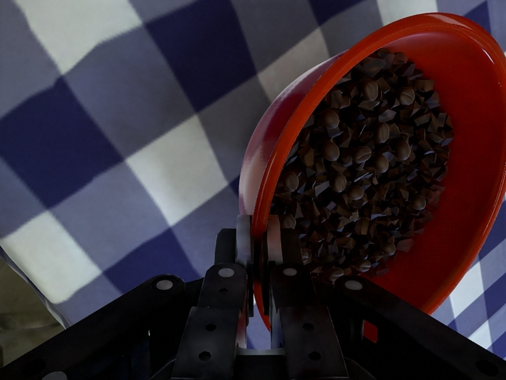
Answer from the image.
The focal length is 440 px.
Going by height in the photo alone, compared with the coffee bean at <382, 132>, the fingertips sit lower.
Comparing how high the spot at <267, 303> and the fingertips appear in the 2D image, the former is lower.
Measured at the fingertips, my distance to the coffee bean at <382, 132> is 8cm.
